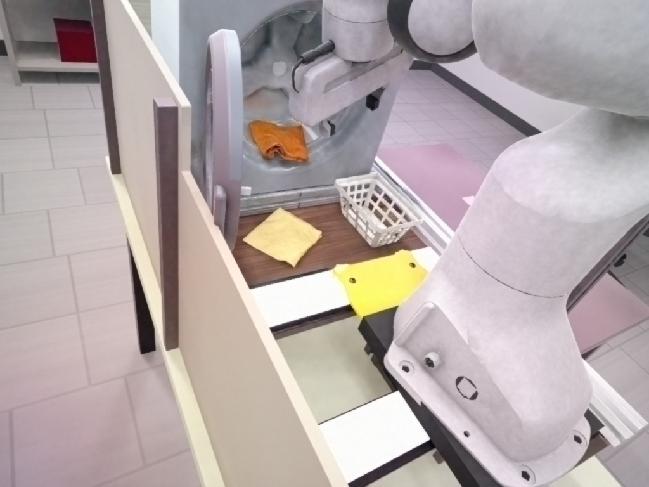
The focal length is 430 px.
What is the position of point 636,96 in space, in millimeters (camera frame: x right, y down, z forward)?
(180, -85, 246)

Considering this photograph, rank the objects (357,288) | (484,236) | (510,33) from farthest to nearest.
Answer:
(357,288) > (484,236) > (510,33)

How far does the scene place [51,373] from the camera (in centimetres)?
134.1

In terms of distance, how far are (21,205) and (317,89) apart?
1857mm

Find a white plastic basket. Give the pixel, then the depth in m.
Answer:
(372, 224), 0.718 m

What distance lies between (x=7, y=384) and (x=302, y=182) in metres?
1.17

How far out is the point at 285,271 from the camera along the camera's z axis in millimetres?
676

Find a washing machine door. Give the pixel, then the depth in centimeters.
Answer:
(220, 97), 38.3 centimeters

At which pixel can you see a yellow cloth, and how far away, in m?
[273, 236], 0.720 m

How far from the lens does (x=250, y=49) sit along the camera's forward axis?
69.4cm

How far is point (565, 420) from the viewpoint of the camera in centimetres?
36.2

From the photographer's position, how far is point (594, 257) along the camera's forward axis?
12.75 inches

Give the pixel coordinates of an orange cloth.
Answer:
[265,130]

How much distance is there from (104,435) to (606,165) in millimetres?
1401

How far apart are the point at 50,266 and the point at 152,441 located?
32.59 inches

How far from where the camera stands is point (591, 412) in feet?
1.45

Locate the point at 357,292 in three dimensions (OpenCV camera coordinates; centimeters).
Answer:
(4.0, 6.0, 52.9)

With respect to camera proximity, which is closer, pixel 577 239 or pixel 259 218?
pixel 577 239

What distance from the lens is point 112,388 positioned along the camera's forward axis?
53.05 inches

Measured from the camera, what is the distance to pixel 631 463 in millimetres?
1560
